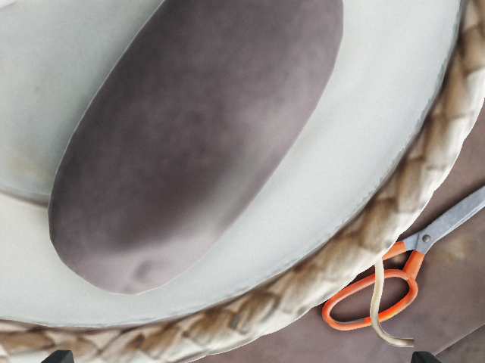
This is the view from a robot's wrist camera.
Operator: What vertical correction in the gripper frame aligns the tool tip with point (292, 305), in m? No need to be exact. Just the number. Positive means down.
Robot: 0.03
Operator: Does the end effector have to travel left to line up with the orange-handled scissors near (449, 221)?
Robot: no
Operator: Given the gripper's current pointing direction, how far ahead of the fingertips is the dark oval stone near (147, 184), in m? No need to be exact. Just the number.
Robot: 0.05
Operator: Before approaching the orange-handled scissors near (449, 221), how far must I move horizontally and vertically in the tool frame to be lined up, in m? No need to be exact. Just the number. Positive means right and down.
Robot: 0.19, 0.17
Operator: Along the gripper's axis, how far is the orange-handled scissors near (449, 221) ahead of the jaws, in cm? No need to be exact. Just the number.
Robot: 34
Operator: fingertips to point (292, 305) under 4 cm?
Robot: no
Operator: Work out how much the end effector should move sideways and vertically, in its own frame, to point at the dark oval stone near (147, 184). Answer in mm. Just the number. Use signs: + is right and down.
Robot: -26, -16
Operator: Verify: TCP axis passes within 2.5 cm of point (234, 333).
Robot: no
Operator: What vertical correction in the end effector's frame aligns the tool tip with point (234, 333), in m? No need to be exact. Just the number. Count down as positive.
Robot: 0.04
